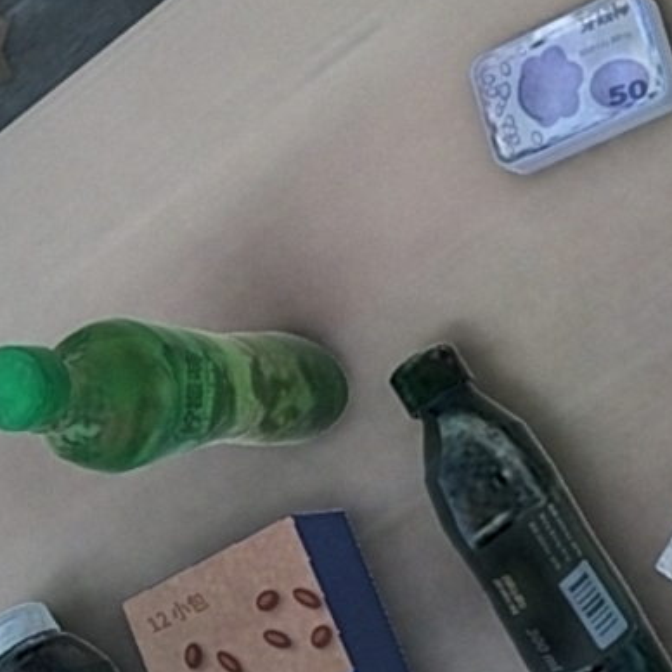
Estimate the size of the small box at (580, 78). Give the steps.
Actual size ≈ 8.4 cm
Edge pixels: (483, 122), (668, 39)
Size in pixels = sqrt((668 - 483)^2 + (122 - 39)^2) = 203 px
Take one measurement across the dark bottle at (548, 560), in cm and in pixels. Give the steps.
Actual size ≈ 5.0 cm
Edge pixels: (486, 598), (593, 534)
Size in pixels = sqrt((593 - 486)^2 + (598 - 534)^2) = 125 px
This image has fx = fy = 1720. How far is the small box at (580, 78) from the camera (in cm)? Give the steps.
Distance = focal length * actual size / size in pixels = 1720 * 8.4 / 203 = 71.2 cm
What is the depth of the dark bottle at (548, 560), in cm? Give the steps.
Distance = focal length * actual size / size in pixels = 1720 * 5.0 / 125 = 68.8 cm
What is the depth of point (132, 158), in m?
0.809
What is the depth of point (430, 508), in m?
0.749
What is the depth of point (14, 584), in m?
0.829
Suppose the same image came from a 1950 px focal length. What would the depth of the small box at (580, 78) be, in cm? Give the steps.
Distance = focal length * actual size / size in pixels = 1950 * 8.4 / 203 = 80.7 cm
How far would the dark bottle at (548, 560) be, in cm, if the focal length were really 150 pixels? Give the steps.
Distance = focal length * actual size / size in pixels = 150 * 5.0 / 125 = 6.0 cm
